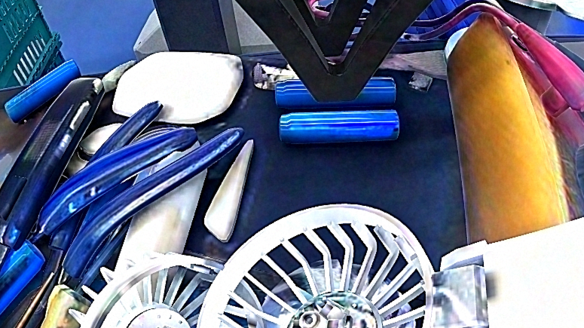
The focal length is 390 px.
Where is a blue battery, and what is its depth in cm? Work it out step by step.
Position in the image: (372, 127)
Edges: (279, 128), (399, 125)
Apparent size = √((399 − 279)² + (128 − 125)²) = 120 px
Actual size ≈ 5.2 cm
Depth = focal length × actual size ÷ apparent size = 390 × 5.2 ÷ 120 = 16.9 cm
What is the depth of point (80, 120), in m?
0.164
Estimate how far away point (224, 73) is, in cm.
20.0
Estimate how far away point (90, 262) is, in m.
0.130
